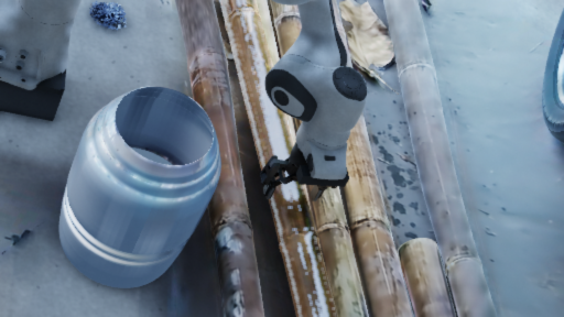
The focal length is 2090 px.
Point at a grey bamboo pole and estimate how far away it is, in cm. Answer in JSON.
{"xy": [445, 204], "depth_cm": 405.3}
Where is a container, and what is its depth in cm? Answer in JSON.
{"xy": [126, 172], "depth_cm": 352.1}
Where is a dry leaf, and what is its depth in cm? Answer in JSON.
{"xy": [375, 45], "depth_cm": 434.5}
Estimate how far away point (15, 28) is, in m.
3.796
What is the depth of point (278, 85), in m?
3.683
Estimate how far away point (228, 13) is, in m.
4.183
